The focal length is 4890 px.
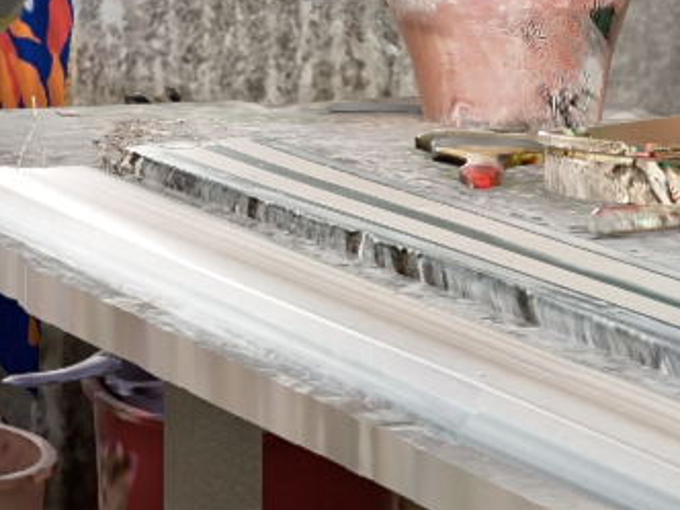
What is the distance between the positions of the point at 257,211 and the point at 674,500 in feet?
3.313

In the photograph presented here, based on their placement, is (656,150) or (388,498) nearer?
(656,150)

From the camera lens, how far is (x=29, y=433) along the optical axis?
4718 mm

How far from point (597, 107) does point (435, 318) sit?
985 mm

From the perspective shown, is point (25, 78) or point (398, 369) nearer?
point (398, 369)

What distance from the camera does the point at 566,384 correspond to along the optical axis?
309.3cm

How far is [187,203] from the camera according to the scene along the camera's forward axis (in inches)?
149.16

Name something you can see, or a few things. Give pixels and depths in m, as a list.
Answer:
- putty knife (633, 222): 3.720 m
- plaster-smeared bucket (506, 25): 4.181 m

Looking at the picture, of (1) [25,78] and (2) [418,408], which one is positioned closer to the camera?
(2) [418,408]

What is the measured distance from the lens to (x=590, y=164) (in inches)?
152.54

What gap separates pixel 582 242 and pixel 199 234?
0.288 metres

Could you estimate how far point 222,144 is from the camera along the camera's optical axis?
4.022 m

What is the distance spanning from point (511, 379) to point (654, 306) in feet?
0.902

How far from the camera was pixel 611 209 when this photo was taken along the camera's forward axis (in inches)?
146.43

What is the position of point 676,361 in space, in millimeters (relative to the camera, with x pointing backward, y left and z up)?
(-3213, -222, -70)

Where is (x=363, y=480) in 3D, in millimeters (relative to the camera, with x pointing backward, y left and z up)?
(-4594, -22, -211)

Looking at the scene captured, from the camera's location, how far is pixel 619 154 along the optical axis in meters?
3.858

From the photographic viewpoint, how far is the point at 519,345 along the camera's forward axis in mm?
3213
